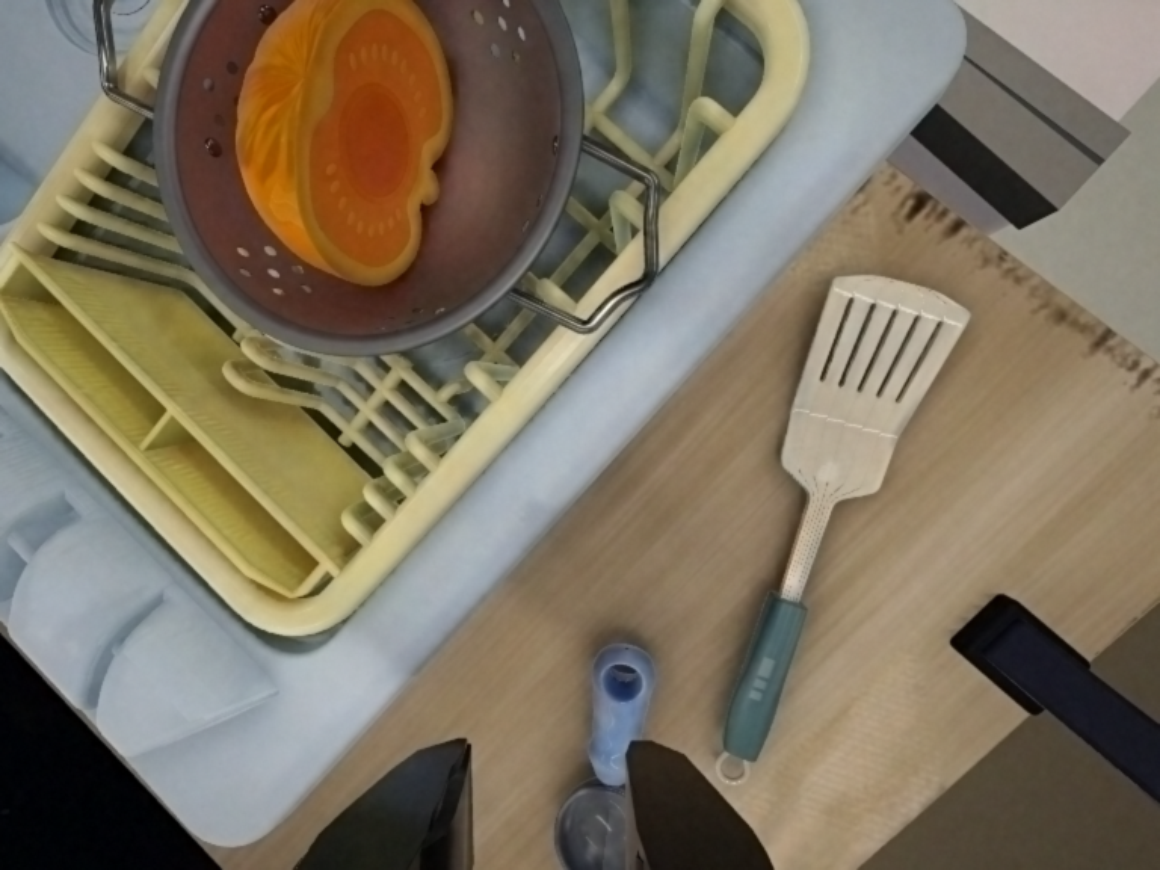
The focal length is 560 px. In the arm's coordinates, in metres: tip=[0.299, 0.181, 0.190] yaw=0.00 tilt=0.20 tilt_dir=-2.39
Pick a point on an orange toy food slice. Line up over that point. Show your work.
Orange toy food slice: pixel (366, 147)
Where the gripper would land: (608, 602)
Gap right in the image ≈ -0.044 m
Gap up in the image ≈ 0.132 m
Image right, in the arm's axes = (cos(yaw), sin(yaw)) = (cos(0.00), sin(0.00)) = (1.000, 0.000)
Image up, in the arm's axes = (-sin(yaw), cos(yaw)) = (0.000, 1.000)
Move = gap right * image right + gap up * image up = -0.044 * (1.000, 0.000) + 0.132 * (0.000, 1.000) = (-0.044, 0.132) m
New position = tip + move = (0.299, 0.181) + (-0.044, 0.132) = (0.255, 0.313) m
Distance to move = sqrt((-0.044)^2 + 0.132^2) = 0.139 m
Lined up before moving (within 0.02 m)? 0.139 >= 0.02, so no
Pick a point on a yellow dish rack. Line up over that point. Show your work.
Yellow dish rack: pixel (201, 481)
Where the gripper would land: (608, 602)
Gap right in the image ≈ -0.098 m
Gap up in the image ≈ 0.056 m
Image right, in the arm's axes = (cos(yaw), sin(yaw)) = (cos(0.00), sin(0.00)) = (1.000, 0.000)
Image up, in the arm's axes = (-sin(yaw), cos(yaw)) = (0.000, 1.000)
Move = gap right * image right + gap up * image up = -0.098 * (1.000, 0.000) + 0.056 * (0.000, 1.000) = (-0.098, 0.056) m
New position = tip + move = (0.299, 0.181) + (-0.098, 0.056) = (0.201, 0.237) m
Distance to move = sqrt((-0.098)^2 + 0.056^2) = 0.113 m
Lined up before moving (within 0.02 m)? 0.113 >= 0.02, so no
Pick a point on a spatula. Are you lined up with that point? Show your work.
Spatula: pixel (846, 459)
Where the gripper would land: (608, 602)
Gap right in the image ≈ 0.084 m
Gap up in the image ≈ 0.057 m
Image right, in the arm's axes = (cos(yaw), sin(yaw)) = (cos(0.00), sin(0.00)) = (1.000, 0.000)
Image up, in the arm's axes = (-sin(yaw), cos(yaw)) = (0.000, 1.000)
Move = gap right * image right + gap up * image up = 0.084 * (1.000, 0.000) + 0.057 * (0.000, 1.000) = (0.084, 0.057) m
New position = tip + move = (0.299, 0.181) + (0.084, 0.057) = (0.383, 0.238) m
Distance to move = sqrt(0.084^2 + 0.057^2) = 0.102 m
Lined up (within 0.02 m)? 0.102 >= 0.02, so no
